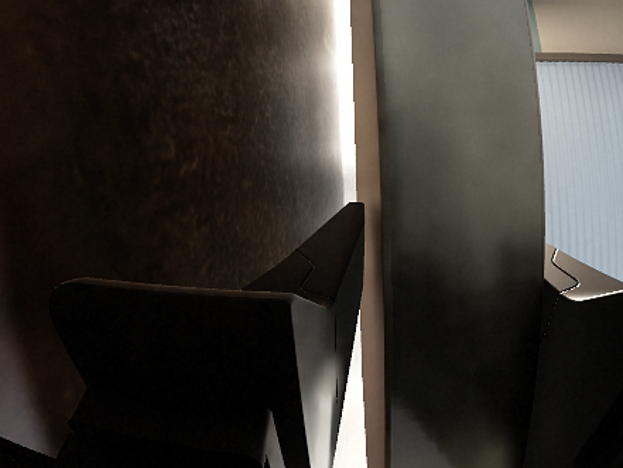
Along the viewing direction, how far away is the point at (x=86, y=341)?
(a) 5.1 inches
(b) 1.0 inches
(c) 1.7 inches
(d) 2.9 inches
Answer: c
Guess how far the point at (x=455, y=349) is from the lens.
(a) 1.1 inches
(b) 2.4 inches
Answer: b
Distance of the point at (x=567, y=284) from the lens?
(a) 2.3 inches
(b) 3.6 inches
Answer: a
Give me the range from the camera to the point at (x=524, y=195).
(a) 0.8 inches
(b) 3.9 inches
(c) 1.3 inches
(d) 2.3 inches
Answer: d
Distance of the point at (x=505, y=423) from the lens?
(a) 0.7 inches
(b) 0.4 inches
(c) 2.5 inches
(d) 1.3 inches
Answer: c
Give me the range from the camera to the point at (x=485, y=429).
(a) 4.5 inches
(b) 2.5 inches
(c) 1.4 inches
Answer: b
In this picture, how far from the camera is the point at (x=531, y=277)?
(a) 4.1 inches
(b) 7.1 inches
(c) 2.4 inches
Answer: c
